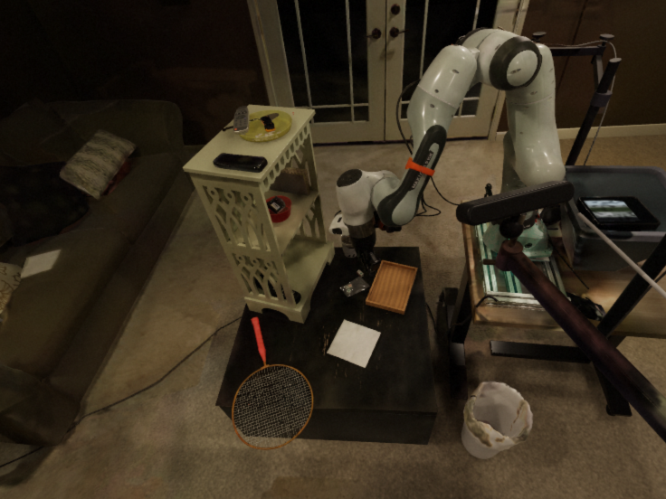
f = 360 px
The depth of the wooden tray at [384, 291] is 1.58 m.
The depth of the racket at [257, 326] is 1.50 m.
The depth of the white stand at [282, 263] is 1.28 m.
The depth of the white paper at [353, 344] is 1.42 m.
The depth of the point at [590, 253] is 1.07 m.
